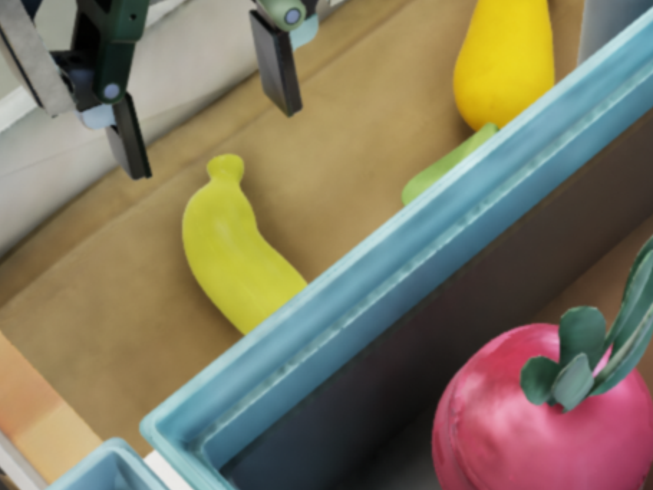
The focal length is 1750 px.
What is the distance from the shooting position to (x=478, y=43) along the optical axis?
2.341 feet

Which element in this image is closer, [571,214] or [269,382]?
[269,382]

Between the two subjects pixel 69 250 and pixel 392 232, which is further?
pixel 69 250

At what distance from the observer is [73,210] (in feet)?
2.319

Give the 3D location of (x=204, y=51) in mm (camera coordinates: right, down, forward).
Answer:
(-49, -79, 708)

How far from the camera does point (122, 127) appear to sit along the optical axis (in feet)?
2.016

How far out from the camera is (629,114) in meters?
0.437

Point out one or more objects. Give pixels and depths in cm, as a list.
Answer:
- yellow toy (218, 217): 67.2 cm
- red radish (518, 408): 37.7 cm

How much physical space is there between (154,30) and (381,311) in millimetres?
296

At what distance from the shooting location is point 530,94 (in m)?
0.700

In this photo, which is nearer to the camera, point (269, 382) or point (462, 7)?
point (269, 382)

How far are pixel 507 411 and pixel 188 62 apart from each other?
1.176 ft

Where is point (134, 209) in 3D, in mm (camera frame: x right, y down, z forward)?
(-78, -15, 708)

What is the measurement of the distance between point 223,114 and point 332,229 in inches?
2.81

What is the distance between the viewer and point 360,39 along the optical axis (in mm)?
749

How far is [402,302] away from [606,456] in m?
0.064

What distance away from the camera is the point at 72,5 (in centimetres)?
141.6

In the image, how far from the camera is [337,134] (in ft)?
2.385
